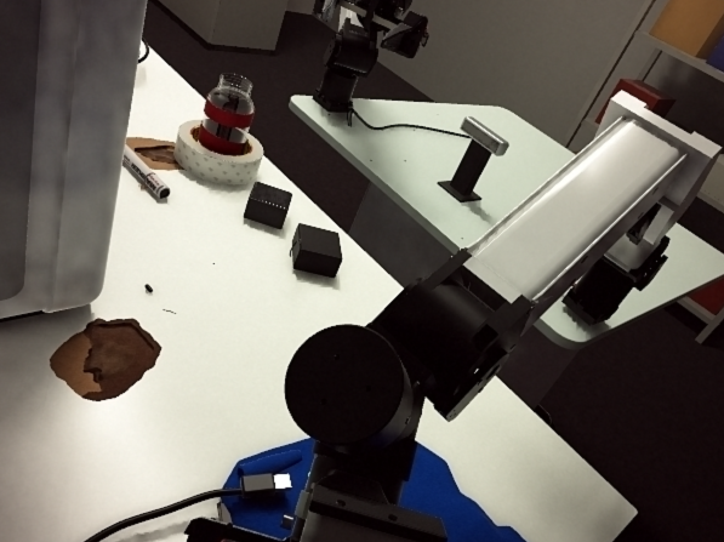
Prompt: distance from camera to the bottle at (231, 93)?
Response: ~30.3 inches

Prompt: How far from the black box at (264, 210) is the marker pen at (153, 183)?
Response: ~5.2 inches

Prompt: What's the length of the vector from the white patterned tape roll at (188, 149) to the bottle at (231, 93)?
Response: ~3.5 inches

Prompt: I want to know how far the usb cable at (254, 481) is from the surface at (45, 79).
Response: ~12.0 inches

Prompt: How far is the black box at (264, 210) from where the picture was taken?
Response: ~29.6 inches

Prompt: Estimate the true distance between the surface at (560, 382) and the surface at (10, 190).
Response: ~75.5 inches

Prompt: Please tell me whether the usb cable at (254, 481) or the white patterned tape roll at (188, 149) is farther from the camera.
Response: the white patterned tape roll

